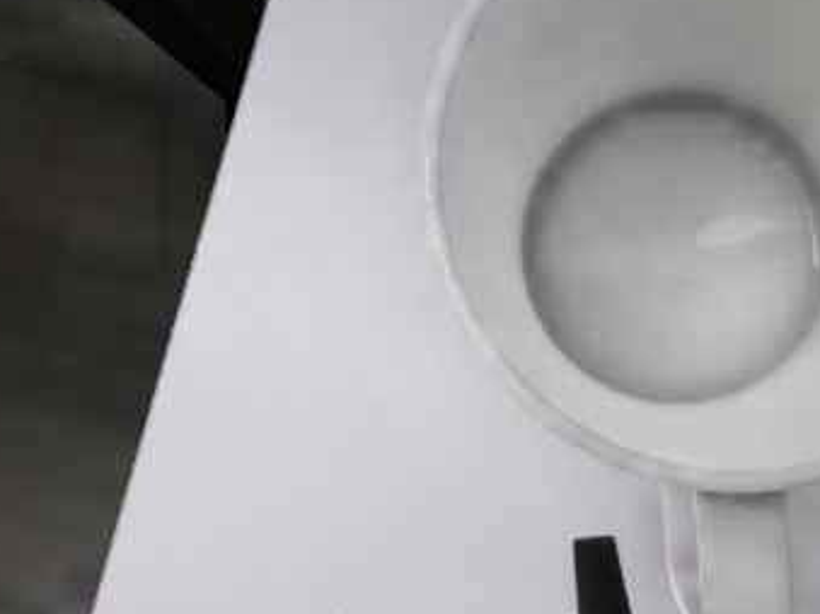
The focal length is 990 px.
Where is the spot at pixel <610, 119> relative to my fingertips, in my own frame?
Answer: 15 mm left, then 77 mm up, then 75 mm forward
